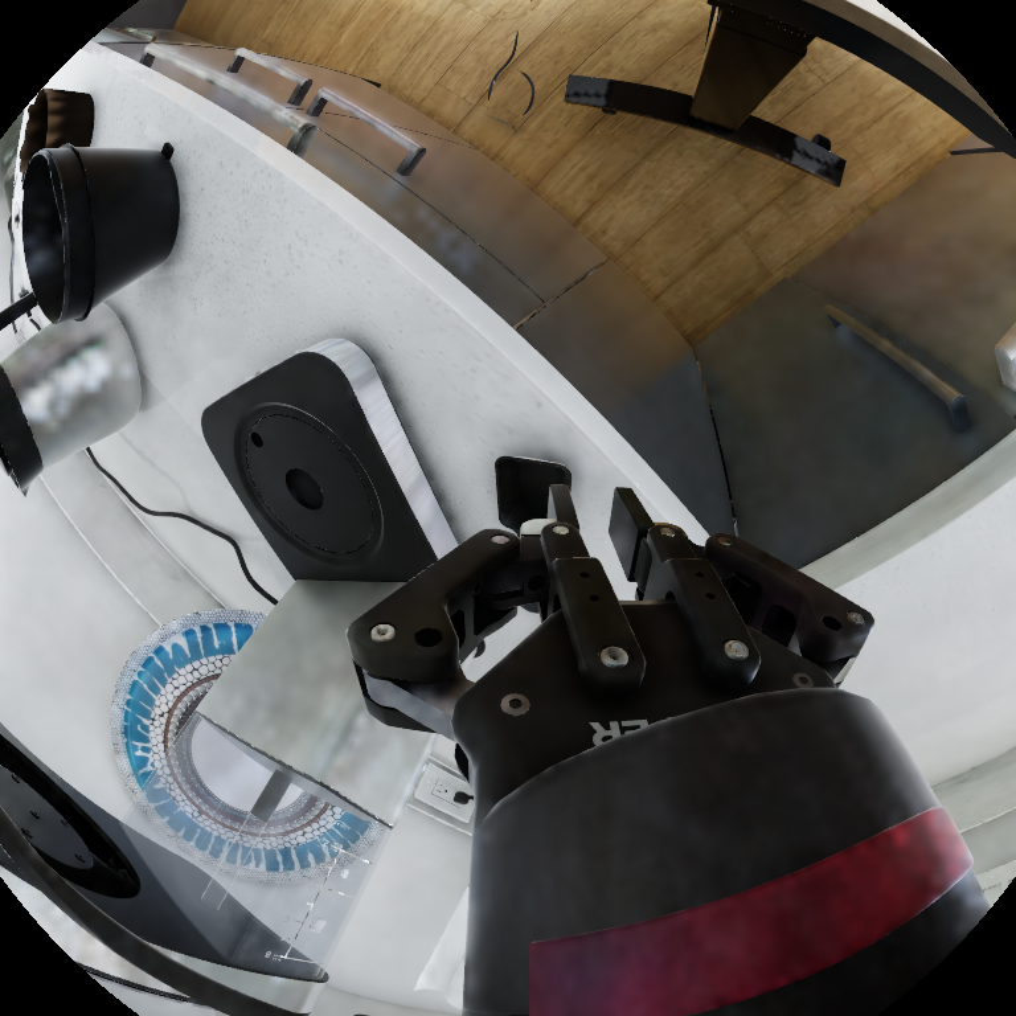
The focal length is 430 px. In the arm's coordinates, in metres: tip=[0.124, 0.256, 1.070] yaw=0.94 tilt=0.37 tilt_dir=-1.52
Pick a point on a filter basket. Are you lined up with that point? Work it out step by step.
Filter basket: at (114, 218)
Going straight down, the gripper lands at: (644, 272)
Offset right in the image ≈ -0.312 m
Offset up in the image ≈ 0.154 m
Image right, in the arm's axes = (cos(yaw), sin(yaw)) = (cos(0.94), sin(0.94)) = (0.590, 0.808)
Image up, in the arm's axes = (-sin(yaw), cos(yaw)) = (-0.808, 0.590)
Move = offset right × image right + offset up × image up = -0.312 × (0.590, 0.808) + 0.154 × (-0.808, 0.590) = (-0.309, -0.161) m
New position = tip + move = (0.124, 0.256) + (-0.309, -0.161) = (-0.185, 0.095) m
Length of the move = √((-0.309)² + (-0.161)²) = 0.348 m
Lined up (within 0.02 m)? 0.348 ≥ 0.02, so no
